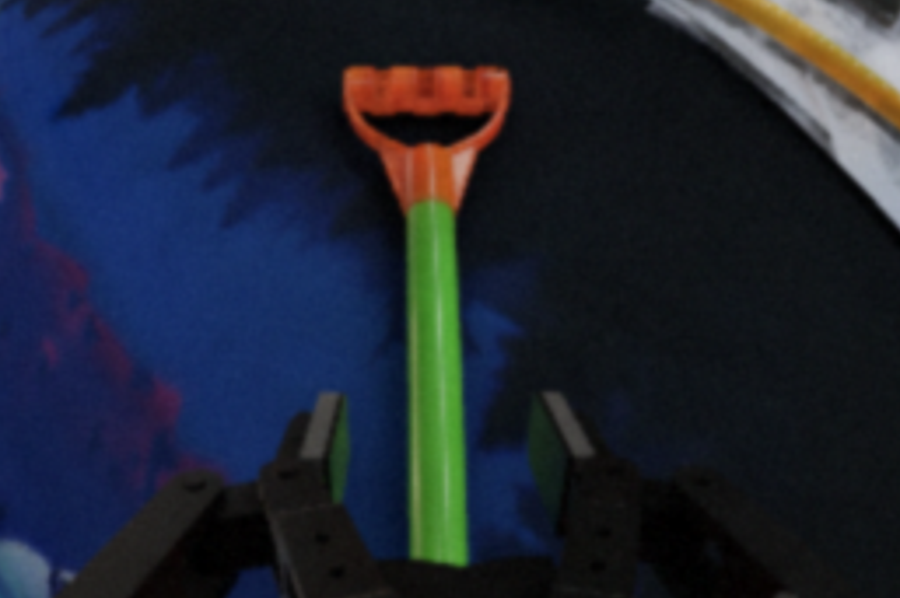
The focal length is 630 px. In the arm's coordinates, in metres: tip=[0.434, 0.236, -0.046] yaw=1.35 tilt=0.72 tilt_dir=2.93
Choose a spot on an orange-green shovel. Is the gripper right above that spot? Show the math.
Orange-green shovel: pixel (439, 389)
Going straight down, the gripper lands at: (434, 459)
Error right in the image ≈ 0.003 m
Error up in the image ≈ 0.024 m
Image right, in the arm's axes = (cos(yaw), sin(yaw)) = (cos(1.35), sin(1.35)) = (0.219, 0.976)
Image up, in the arm's axes = (-sin(yaw), cos(yaw)) = (-0.976, 0.219)
Move = error right · image right + error up · image up = 0.003 · (0.219, 0.976) + 0.024 · (-0.976, 0.219) = (-0.023, 0.008) m
Goal = tip + move = (0.434, 0.236) + (-0.023, 0.008) = (0.411, 0.244) m
Distance to move = √((-0.023)² + 0.008²) = 0.024 m
Lined up (within 0.02 m)? 0.024 ≥ 0.02, so no
